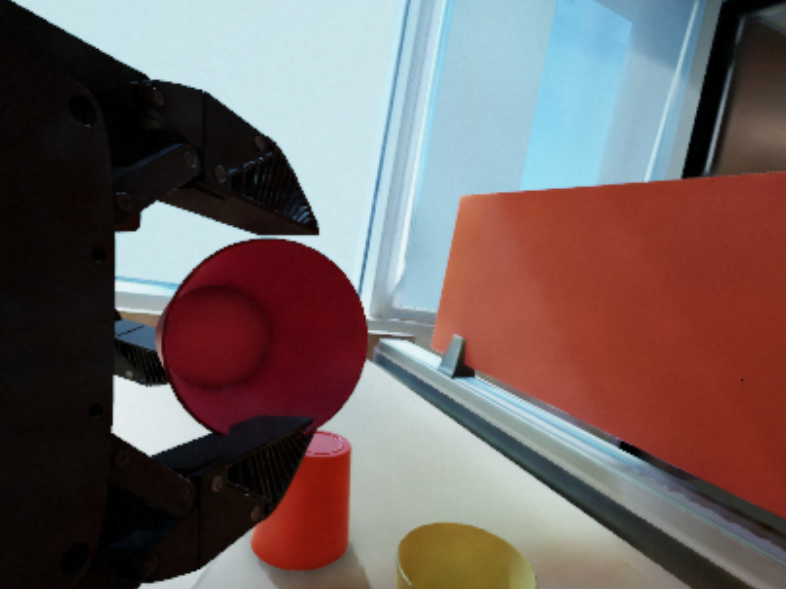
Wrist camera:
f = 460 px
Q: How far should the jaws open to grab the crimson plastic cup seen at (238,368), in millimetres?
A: The crimson plastic cup seen at (238,368): about 77 millimetres.
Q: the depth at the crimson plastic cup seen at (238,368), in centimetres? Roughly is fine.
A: Somewhere near 23 centimetres.
